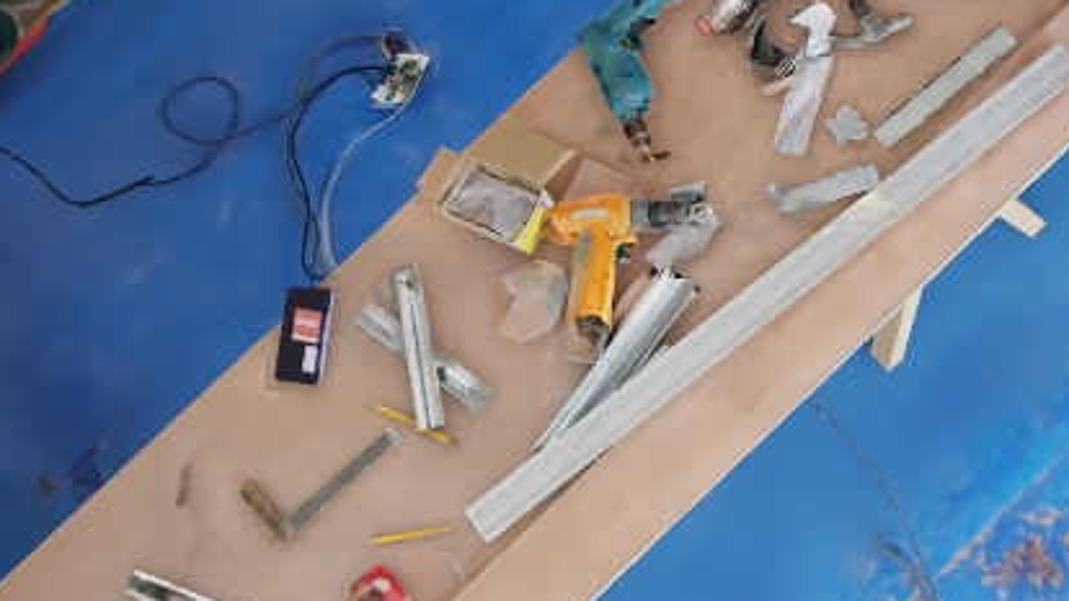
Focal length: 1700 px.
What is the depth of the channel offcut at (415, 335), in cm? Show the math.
Physical size ≈ 22.7 cm
Edge pixels: (405, 268), (431, 427)
Size in the image = sqrt((431 - 405)^2 + (427 - 268)^2) = 161 px
Distance from the camera = focal length * physical size / size in the image = 1700 * 22.7 / 161 = 239.7 cm
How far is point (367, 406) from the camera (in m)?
2.359
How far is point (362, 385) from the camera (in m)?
2.371
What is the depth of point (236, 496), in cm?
235.6
